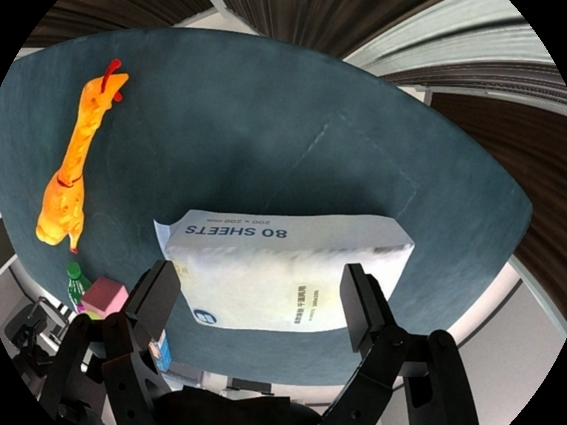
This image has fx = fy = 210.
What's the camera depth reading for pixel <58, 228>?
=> 17cm
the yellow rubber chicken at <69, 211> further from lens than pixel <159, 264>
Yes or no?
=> yes
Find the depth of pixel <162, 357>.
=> 35cm
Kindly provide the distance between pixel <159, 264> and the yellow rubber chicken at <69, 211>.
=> 23cm
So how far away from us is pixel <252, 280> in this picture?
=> 17cm
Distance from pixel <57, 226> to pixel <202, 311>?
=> 24cm
